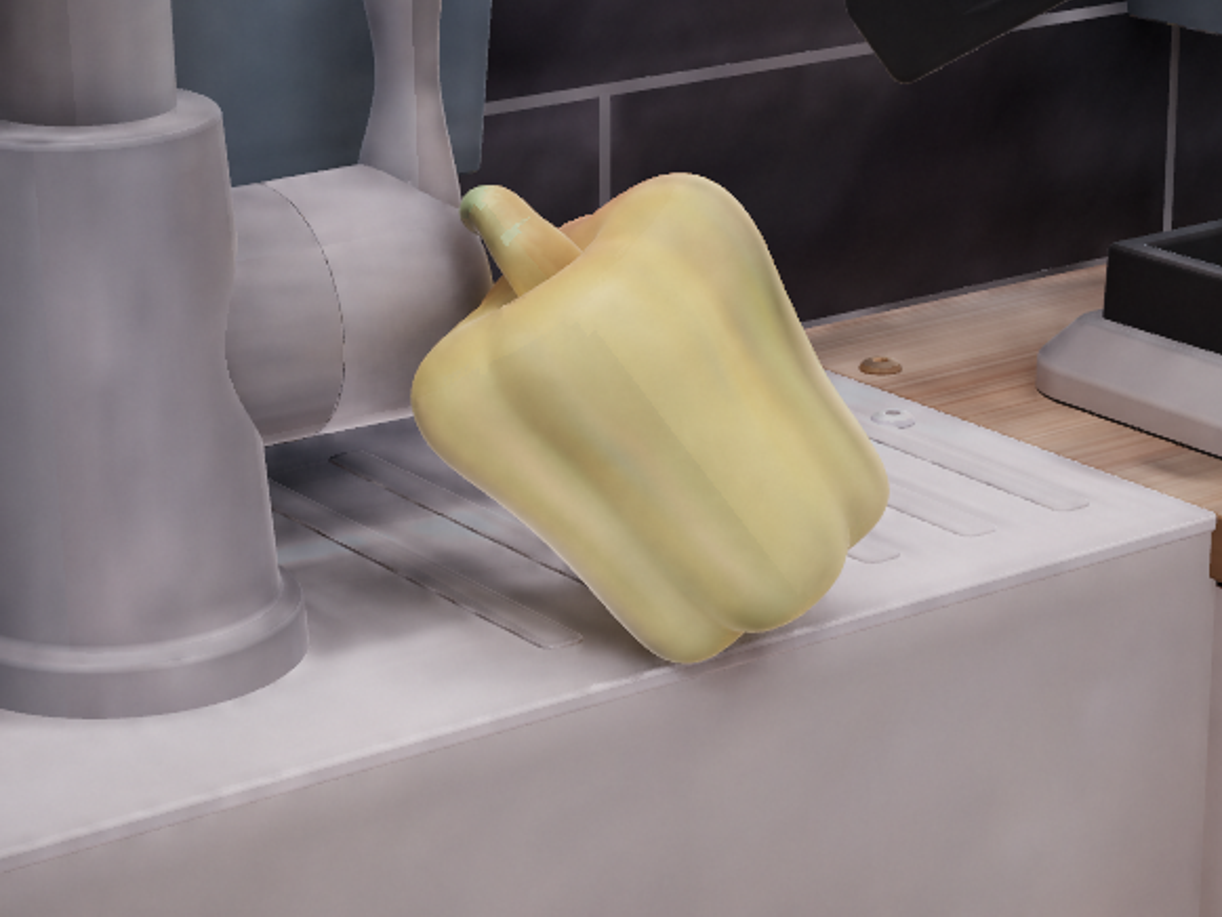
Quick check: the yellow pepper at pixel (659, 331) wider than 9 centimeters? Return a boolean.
False
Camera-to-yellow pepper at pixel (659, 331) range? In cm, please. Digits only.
43
